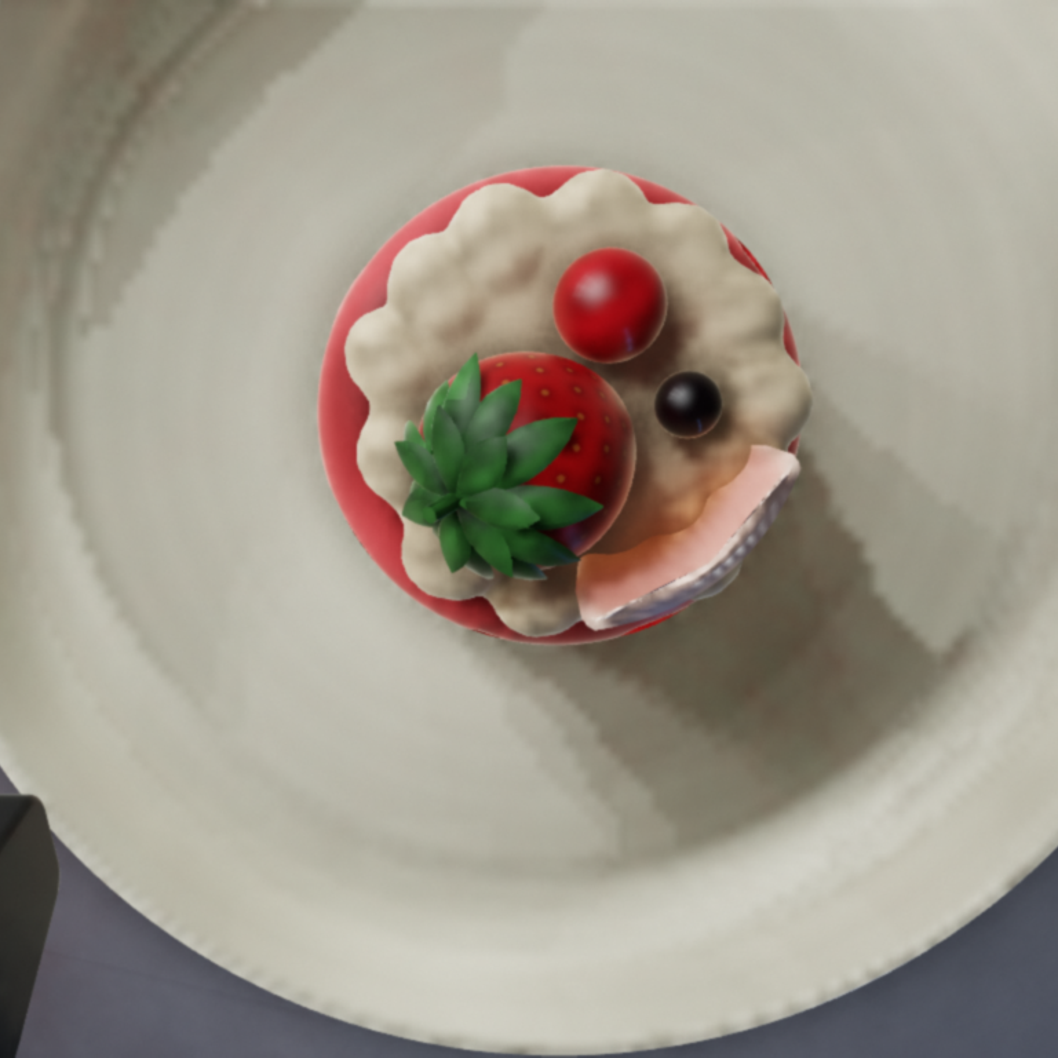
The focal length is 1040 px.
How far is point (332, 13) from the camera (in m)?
0.16
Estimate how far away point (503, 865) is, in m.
0.18
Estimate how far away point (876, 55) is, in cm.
16.2
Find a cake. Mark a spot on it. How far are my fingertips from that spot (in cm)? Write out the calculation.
Where the fingertips would meet: pixel (570, 840), depth ~ 8.8 cm
Cake: pixel (502, 452), depth ~ 10.4 cm
Forward = object depth - fingertip depth = 10.4 - 8.8 = 1.6 cm
Right of the fingertips ~ -0.5 cm
Down from the fingertips ~ -3.4 cm
Straight-line distance = sqrt(forward**2 + right**2 + down**2) = sqrt(1.6**2 + (-0.5)**2 + (-3.4)**2) = 3.8 cm
